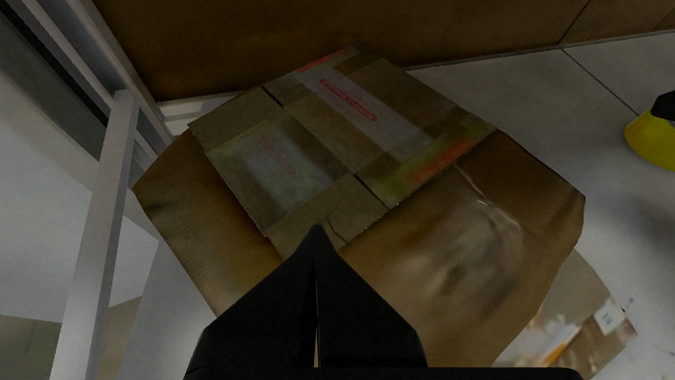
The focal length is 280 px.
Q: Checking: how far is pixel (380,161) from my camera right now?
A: About 0.239 m.
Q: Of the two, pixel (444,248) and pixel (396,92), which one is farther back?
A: Pixel (396,92).
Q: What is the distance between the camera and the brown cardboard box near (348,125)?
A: About 0.262 m.
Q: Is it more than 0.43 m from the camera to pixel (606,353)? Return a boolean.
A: False
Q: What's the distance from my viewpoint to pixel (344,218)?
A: About 0.210 m.
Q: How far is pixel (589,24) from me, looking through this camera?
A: About 0.530 m.
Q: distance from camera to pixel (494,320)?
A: About 0.188 m.
